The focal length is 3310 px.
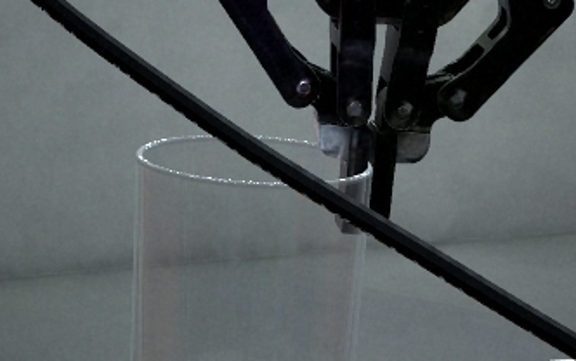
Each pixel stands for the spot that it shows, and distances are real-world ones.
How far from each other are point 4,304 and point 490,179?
0.442 metres

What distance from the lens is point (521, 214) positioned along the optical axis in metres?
2.536

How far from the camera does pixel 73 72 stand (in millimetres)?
2338

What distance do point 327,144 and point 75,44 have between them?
1215 mm

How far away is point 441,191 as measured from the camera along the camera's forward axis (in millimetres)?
2498

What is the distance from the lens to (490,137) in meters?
2.509

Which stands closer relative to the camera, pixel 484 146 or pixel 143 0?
pixel 143 0

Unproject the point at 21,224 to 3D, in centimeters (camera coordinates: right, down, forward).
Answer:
(-18.8, 3.1, 233.8)

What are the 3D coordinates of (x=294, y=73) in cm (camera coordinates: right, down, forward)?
(0.2, -3.6, 112.3)

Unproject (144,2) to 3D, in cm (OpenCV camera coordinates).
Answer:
(-10.2, -12.6, 235.8)

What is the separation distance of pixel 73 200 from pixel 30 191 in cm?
3.5

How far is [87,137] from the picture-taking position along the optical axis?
92.54 inches

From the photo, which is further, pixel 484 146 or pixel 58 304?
pixel 484 146

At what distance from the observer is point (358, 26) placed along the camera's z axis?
1118 millimetres

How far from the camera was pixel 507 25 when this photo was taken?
3.712 feet

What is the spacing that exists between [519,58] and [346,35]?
0.200 feet

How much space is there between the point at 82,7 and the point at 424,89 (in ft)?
4.018

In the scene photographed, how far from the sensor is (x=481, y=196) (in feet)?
8.253

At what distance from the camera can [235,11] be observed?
1.116m

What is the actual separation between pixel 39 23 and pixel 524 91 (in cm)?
40.7

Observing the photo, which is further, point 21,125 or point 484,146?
point 484,146
